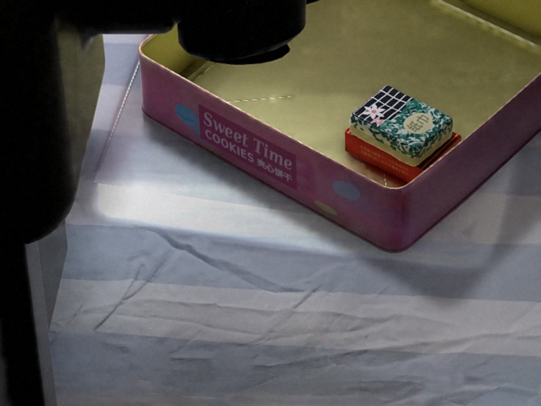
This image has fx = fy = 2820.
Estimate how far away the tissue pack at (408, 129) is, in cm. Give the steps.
Physical size ≈ 7.6 cm
Edges: (362, 104), (439, 146)
Size in pixels = √((439 − 362)² + (146 − 104)²) = 88 px
Distance = focal length × physical size / size in pixels = 2820 × 7.6 / 88 = 243.5 cm
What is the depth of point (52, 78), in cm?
178.8
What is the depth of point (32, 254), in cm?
189.3
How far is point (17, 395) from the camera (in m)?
1.95
